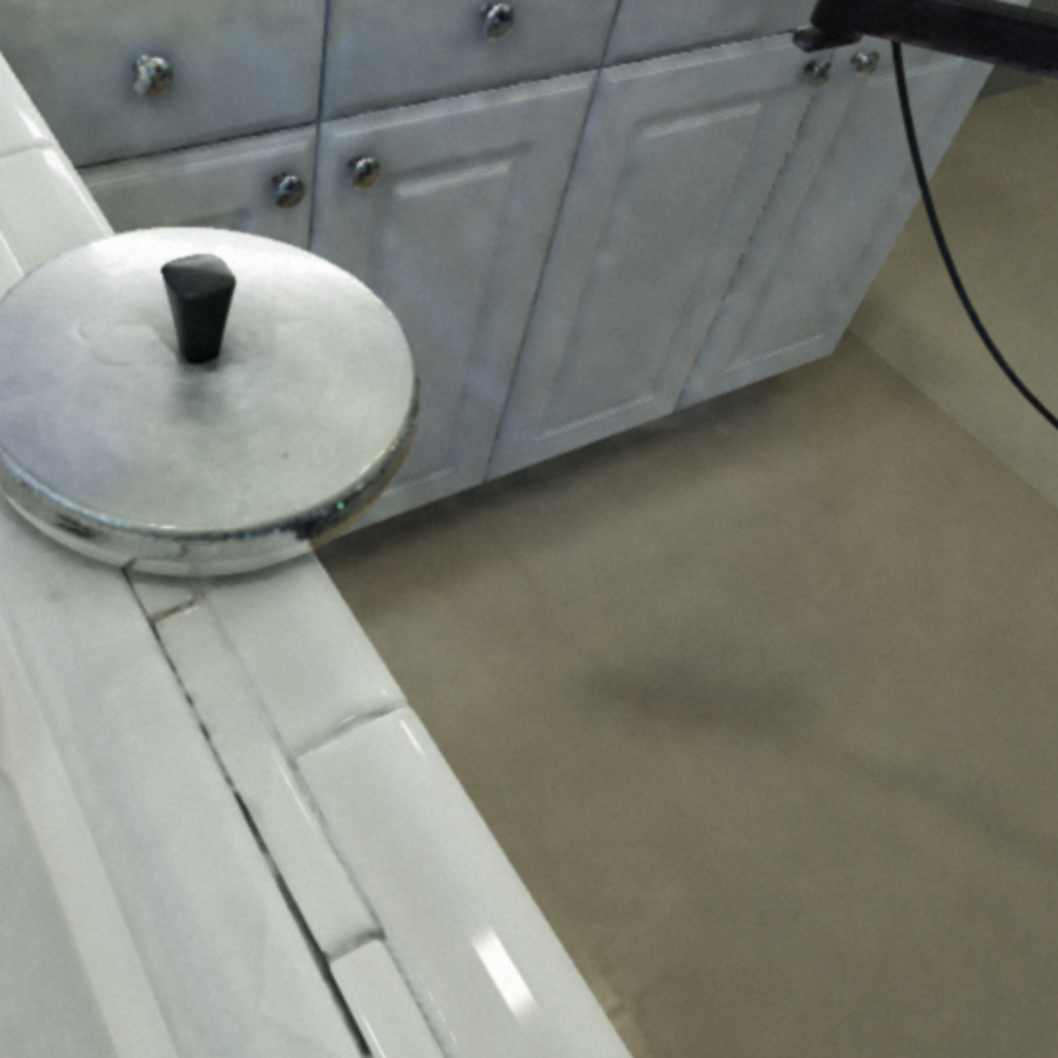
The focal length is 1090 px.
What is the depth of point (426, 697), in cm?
137.9
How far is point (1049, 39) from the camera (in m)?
0.51
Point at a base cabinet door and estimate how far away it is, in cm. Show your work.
Position in the image: (655, 282)
Edges: (527, 465), (728, 40)
Size in the image = sqrt((728 - 527)**2 + (465 - 40)**2) = 470 px
Actual size ~ 60.1 cm
Depth = focal length * actual size / size in the image = 1090 * 60.1 / 470 = 139.4 cm
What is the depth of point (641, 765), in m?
1.35
